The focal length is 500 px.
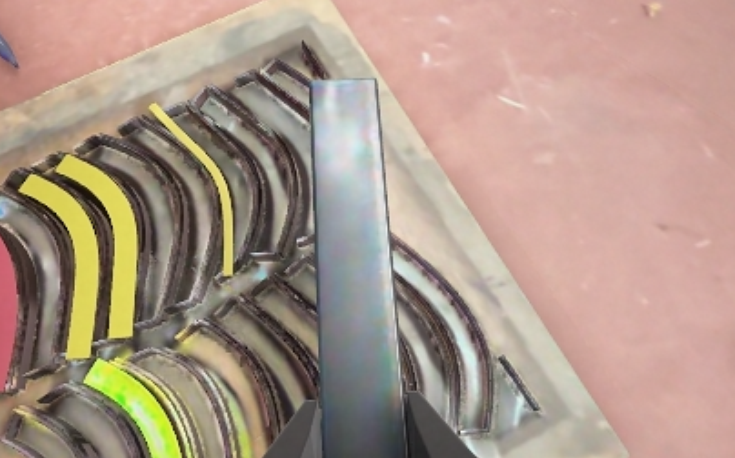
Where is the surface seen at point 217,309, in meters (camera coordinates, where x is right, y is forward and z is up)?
(-0.060, 0.197, -0.032)

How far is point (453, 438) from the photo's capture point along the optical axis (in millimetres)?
82

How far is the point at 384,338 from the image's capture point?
117 millimetres

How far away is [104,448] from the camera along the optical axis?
178 millimetres

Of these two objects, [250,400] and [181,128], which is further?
[181,128]

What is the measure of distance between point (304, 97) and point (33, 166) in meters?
0.119

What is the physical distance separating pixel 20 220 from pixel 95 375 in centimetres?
8.0

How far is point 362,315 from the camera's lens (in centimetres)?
11.9

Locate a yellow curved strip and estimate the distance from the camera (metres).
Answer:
(202, 155), 0.216 metres

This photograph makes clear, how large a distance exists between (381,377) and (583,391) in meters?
0.108

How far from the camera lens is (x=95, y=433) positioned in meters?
0.180

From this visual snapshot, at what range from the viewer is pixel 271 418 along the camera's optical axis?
0.176 m

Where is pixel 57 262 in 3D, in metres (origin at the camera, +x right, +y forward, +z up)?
(-0.127, 0.207, -0.014)

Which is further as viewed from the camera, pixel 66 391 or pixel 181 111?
pixel 181 111

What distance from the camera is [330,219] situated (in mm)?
129

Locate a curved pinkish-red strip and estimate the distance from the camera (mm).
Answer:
(8, 324), 190 mm

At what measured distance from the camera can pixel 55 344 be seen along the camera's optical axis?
188 mm

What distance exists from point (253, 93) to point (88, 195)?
0.277 feet

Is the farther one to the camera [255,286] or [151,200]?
[151,200]
